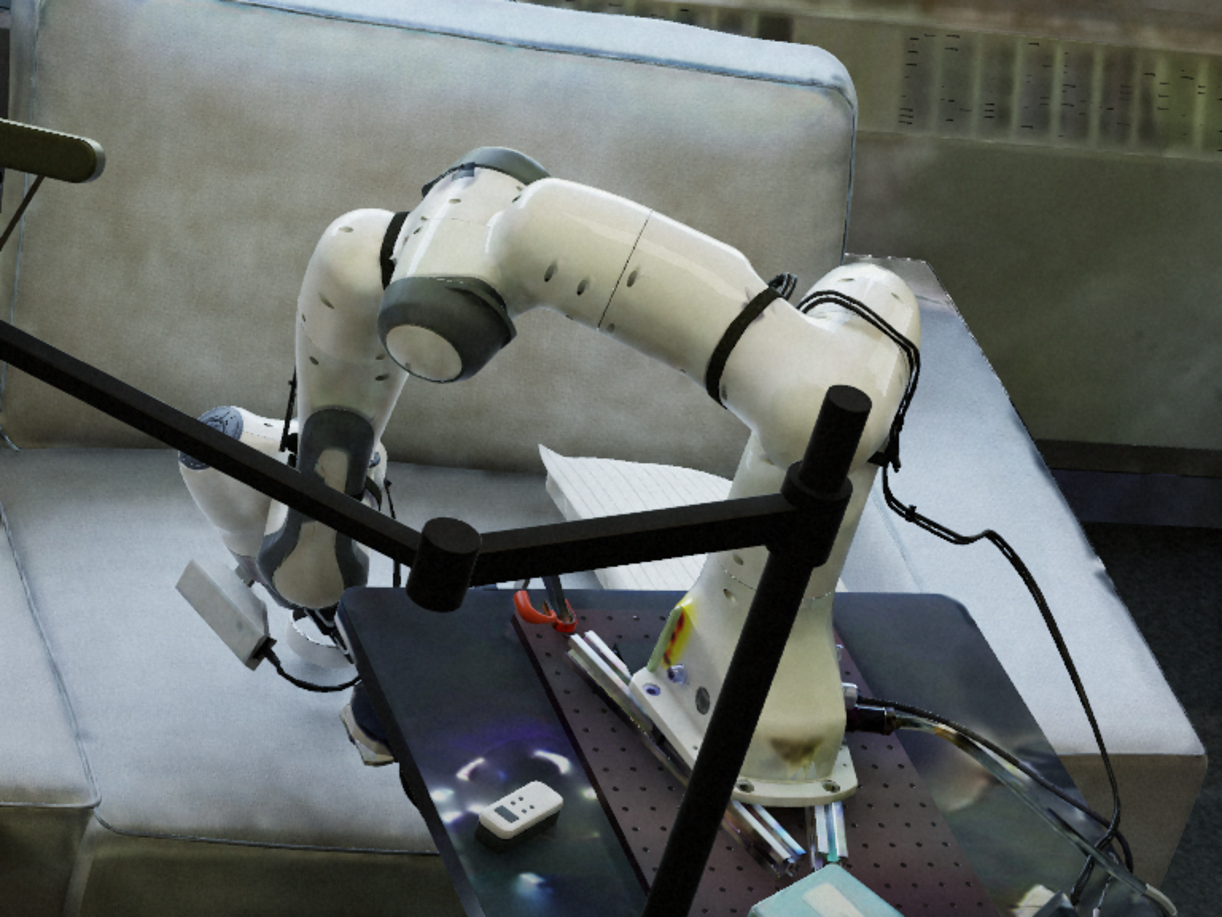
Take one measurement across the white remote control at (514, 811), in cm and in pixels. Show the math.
Actual size ≈ 4.0 cm
Opposite edges: (506, 796), (530, 838)
Size in pixels = √((530 - 506)² + (838 - 796)²) = 48 px
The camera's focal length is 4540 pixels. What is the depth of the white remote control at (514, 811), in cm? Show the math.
Distance from the camera = focal length · actual size / size in pixels = 4540 · 4.0 / 48 = 378.3 cm
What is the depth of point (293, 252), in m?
4.61
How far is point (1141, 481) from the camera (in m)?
5.75
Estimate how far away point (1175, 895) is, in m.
5.16
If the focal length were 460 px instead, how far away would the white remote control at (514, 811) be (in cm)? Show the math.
Distance from the camera = focal length · actual size / size in pixels = 460 · 4.0 / 48 = 38.3 cm
